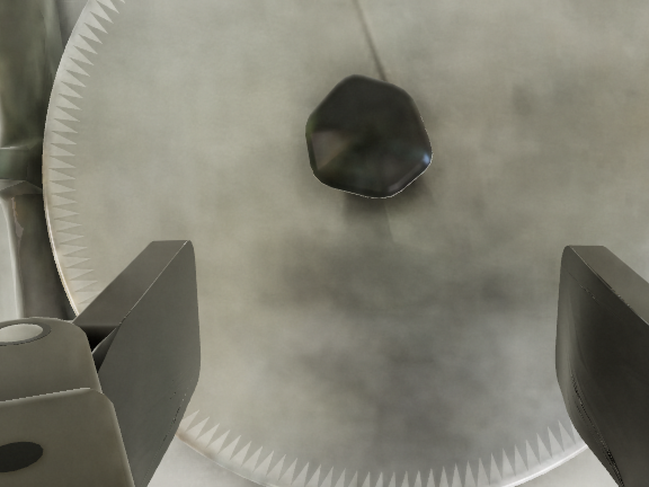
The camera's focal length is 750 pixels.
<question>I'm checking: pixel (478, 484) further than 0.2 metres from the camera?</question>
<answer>nope</answer>
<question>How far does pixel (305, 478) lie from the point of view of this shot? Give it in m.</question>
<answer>approx. 0.164 metres</answer>
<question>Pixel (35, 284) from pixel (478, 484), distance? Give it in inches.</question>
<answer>approx. 4.5 inches</answer>
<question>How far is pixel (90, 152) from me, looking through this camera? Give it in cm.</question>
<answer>approx. 17.1 centimetres</answer>
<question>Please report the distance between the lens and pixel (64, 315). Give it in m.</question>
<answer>approx. 0.187 metres</answer>
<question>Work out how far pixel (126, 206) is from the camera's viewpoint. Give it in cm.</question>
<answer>approx. 16.9 centimetres</answer>
